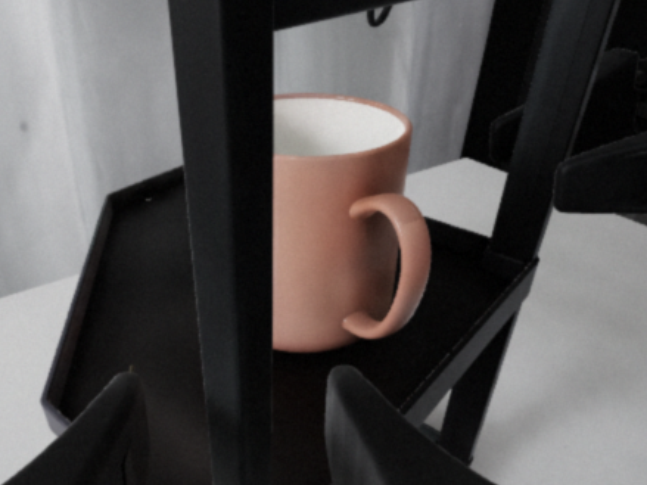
(1) What's the depth to pixel 358,469?
Solution: I'd say 3.6 inches.
(2) What's the depth to pixel 404,392?
Solution: I'd say 8.5 inches.
(3) What's the depth to pixel 375,177?
Solution: I'd say 7.7 inches.
(4) What's the depth to pixel 444,211?
Solution: I'd say 29.2 inches.
(5) What's the depth to pixel 3,425?
Solution: I'd say 14.9 inches.
(6) What's the depth to pixel 643,269?
Solution: I'd say 25.2 inches.
(7) Compute the depth of pixel 134,282 in camera coordinates.
Solution: It's roughly 10.6 inches from the lens.
(8) If you stretched a string from pixel 3,425 straight to pixel 134,282, how long would it be?
Solution: Estimated: 8.7 inches.
